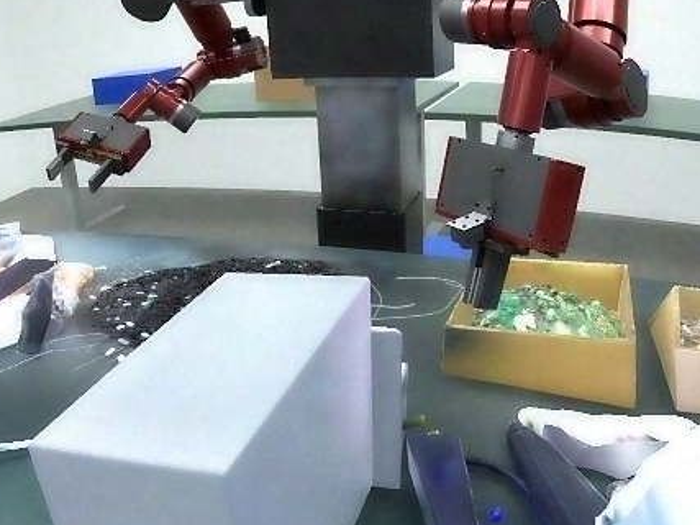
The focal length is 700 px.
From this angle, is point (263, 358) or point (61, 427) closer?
point (61, 427)

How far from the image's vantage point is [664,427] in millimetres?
560

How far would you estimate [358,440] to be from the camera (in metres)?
0.498

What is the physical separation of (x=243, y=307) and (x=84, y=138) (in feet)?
2.682

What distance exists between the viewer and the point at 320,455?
41.5 centimetres

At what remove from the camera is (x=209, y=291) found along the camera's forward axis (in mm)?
484

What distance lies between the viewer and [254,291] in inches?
18.85

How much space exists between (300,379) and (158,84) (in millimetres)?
1075

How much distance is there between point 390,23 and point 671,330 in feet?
2.104

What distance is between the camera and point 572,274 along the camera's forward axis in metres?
0.851

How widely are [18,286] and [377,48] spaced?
669mm

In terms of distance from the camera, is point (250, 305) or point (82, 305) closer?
point (250, 305)

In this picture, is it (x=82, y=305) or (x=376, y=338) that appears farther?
(x=82, y=305)

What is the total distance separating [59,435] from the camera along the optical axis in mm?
319

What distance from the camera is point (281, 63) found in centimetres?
115.3

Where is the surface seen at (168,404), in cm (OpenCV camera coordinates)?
(-9.3, 7.2, 34.4)

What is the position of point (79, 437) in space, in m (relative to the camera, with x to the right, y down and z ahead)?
(-0.133, 0.085, 0.317)

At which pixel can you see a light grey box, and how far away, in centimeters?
(143, 483), 30.2 centimeters
